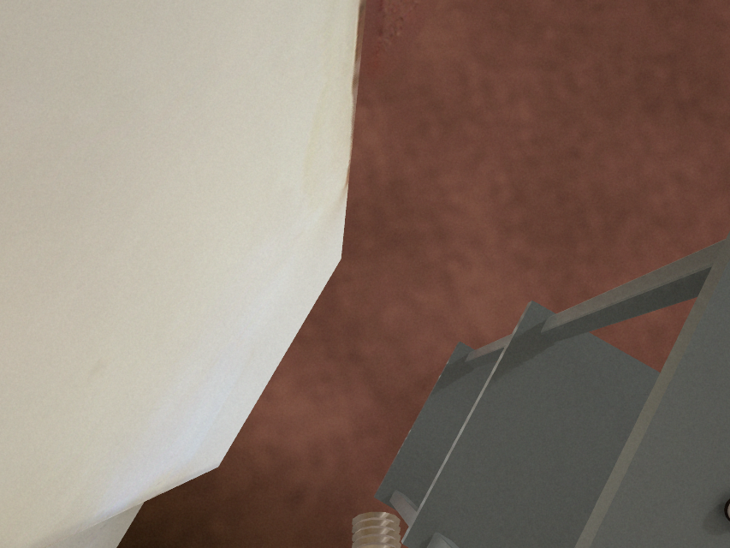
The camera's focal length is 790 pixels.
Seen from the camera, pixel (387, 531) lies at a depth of ninety-two millimetres.
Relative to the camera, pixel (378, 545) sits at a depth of ninety-one millimetres.
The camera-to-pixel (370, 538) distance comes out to ninety-one millimetres.
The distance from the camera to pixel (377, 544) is ninety-one millimetres.
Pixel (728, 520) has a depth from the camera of four hundred nineteen millimetres.
